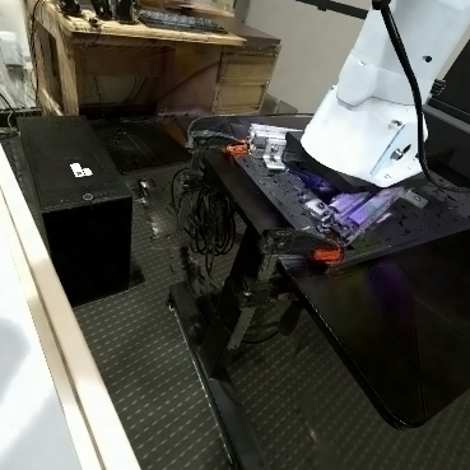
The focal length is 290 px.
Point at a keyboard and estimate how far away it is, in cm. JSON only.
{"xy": [203, 27], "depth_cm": 134.3}
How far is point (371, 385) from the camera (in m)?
0.27
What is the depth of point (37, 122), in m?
1.04
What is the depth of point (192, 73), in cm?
176.4
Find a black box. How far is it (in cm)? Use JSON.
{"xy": [69, 204], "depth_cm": 76.7}
